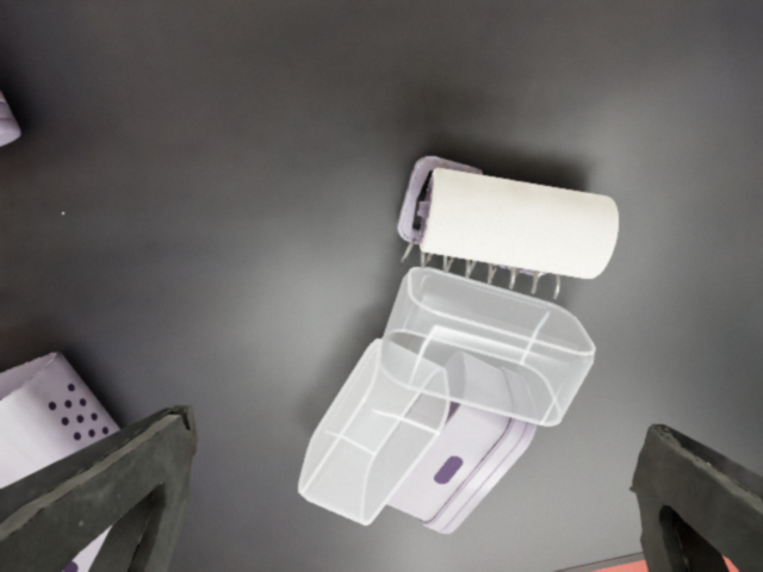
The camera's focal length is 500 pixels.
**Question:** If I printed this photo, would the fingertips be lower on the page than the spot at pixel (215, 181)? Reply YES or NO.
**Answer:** YES.

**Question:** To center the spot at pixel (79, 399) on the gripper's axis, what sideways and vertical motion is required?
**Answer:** Go 147mm left and 79mm down.

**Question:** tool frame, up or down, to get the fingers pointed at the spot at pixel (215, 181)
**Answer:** Move the gripper up.

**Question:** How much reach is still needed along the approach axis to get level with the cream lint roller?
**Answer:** That'd be 86mm.

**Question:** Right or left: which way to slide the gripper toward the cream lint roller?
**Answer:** Going by the photo, right.

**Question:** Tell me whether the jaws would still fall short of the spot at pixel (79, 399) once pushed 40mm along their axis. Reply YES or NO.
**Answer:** YES.

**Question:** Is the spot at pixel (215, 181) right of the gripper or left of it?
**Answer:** Confirmed: left.

